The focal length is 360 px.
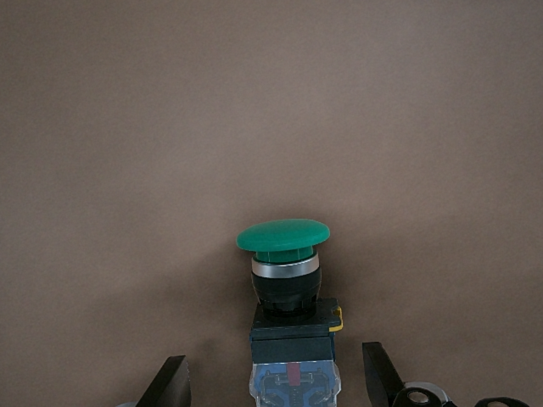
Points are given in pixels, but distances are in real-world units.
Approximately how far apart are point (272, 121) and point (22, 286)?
15.0 cm

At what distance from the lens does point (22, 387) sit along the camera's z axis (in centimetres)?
18.4

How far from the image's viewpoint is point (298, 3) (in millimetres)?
164

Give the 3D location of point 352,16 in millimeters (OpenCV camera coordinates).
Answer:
(37, -85, 162)

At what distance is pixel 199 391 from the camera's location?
0.177 metres

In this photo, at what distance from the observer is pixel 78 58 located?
0.564 feet

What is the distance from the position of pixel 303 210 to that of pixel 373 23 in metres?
0.091

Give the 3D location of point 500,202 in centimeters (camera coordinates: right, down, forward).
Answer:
(10.4, -0.1, 16.3)

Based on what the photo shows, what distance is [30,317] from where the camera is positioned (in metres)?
0.181

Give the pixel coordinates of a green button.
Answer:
[289,275]

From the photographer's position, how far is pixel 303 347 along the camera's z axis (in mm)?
141

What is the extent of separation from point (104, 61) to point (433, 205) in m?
0.169

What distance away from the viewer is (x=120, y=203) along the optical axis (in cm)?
17.5

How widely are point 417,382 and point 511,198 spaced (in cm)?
10.1

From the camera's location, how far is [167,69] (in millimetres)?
169
